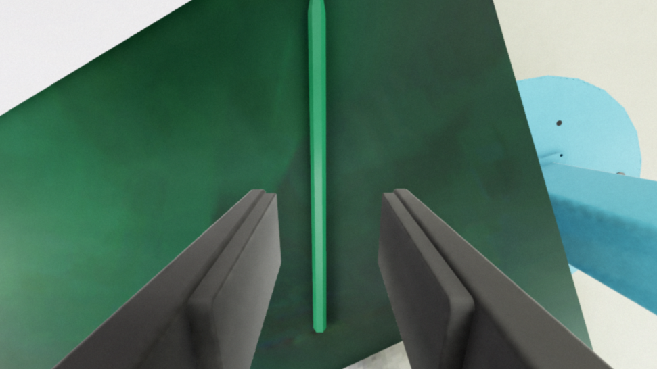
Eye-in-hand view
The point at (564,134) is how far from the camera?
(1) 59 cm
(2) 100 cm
1

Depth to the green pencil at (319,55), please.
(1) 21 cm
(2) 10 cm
2

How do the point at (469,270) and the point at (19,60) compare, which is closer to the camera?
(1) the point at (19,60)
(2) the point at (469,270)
2

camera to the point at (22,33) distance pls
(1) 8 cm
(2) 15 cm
1

